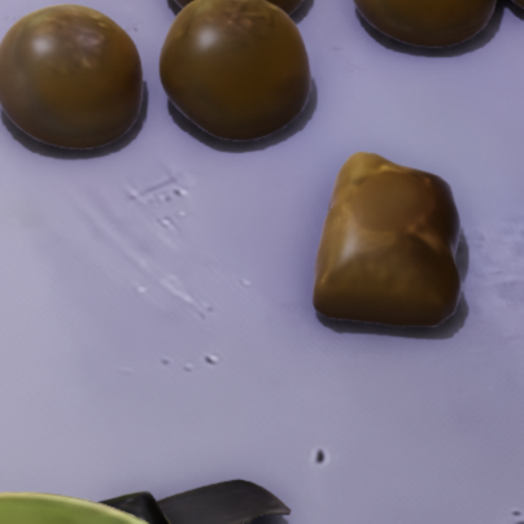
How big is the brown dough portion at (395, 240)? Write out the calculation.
True span ≈ 5.2 cm
Endpoints: (321, 232), (456, 247)
Span in pixels = √((456 − 321)² + (247 − 232)²) = 136 px
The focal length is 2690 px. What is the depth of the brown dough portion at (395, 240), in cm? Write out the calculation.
Distance from the camera = focal length × true span ÷ span in pixels = 2690 × 5.2 ÷ 136 = 102.9 cm
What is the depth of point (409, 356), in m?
1.023
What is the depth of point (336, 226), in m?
1.034
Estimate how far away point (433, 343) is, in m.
1.027
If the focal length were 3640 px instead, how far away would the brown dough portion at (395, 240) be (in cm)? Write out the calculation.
Distance from the camera = focal length × true span ÷ span in pixels = 3640 × 5.2 ÷ 136 = 139.2 cm
